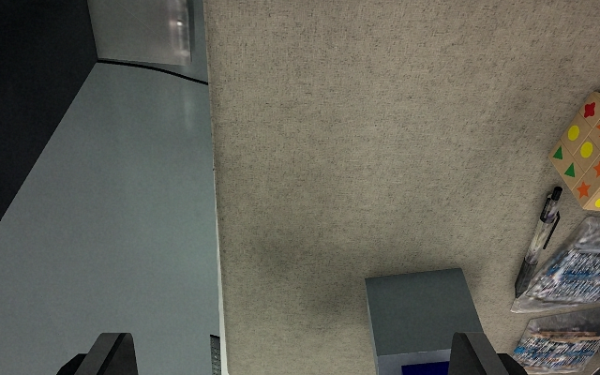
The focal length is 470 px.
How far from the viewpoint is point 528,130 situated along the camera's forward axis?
1.058 ft

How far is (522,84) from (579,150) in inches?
2.33

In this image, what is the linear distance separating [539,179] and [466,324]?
0.430ft

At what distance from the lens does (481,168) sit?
345mm

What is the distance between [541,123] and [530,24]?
0.251 feet

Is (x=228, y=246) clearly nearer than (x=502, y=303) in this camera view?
Yes

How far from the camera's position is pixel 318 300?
456 millimetres

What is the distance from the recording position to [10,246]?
1525mm

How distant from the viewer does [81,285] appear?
5.514ft

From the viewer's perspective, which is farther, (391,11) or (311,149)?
(311,149)

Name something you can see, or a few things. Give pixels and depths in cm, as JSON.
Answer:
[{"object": "grey block", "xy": [415, 328], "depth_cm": 38.9}, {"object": "pen", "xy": [528, 267], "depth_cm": 41.2}]

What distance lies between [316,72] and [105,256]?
1480mm

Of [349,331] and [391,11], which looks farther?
[349,331]

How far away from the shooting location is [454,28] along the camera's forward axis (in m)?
0.271

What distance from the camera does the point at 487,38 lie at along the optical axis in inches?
10.85

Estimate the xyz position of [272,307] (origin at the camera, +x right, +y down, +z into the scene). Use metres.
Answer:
(-0.027, 0.118, 0.462)

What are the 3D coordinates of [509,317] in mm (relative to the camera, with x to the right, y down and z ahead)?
(219, 136, 487)

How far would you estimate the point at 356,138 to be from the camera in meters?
0.323
